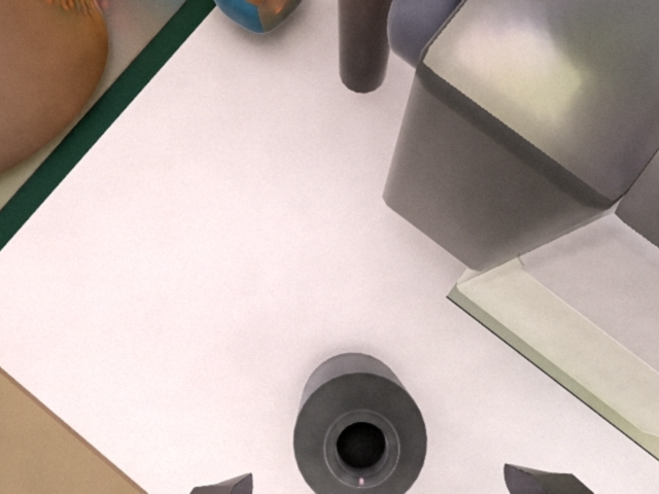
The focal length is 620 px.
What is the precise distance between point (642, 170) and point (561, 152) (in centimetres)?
2.1

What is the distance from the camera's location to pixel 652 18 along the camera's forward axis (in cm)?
16.1

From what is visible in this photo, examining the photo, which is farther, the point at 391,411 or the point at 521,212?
the point at 391,411

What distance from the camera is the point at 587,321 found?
246 millimetres

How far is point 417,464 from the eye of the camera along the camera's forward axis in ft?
0.785

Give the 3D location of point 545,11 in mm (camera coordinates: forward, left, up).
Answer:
(162, -57, 62)

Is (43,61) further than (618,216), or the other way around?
(43,61)

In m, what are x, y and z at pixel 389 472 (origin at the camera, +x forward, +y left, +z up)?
(0.225, -0.022, -0.083)

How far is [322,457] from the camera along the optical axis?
233 millimetres

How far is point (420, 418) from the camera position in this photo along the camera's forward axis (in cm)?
24.3

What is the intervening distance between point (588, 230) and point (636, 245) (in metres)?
0.017

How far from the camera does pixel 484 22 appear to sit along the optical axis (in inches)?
6.36

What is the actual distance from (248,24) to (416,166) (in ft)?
0.655

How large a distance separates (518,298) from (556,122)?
14.9cm

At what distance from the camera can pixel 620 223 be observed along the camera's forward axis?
15.8 cm

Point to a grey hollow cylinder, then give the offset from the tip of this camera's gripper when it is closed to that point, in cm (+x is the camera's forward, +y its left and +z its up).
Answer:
[355, 399], offset (1.5, 0.7, 2.2)

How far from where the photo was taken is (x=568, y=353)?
1.038ft

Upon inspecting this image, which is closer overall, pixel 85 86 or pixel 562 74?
pixel 562 74
